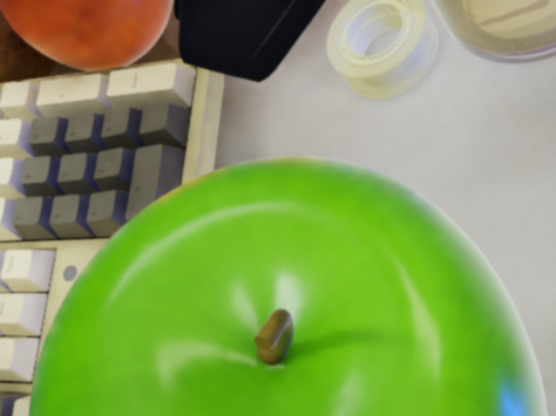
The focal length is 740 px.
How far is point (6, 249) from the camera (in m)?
0.326
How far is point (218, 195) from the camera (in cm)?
10.4
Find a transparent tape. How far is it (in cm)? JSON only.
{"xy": [397, 73], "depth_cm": 30.5}
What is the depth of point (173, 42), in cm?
38.0
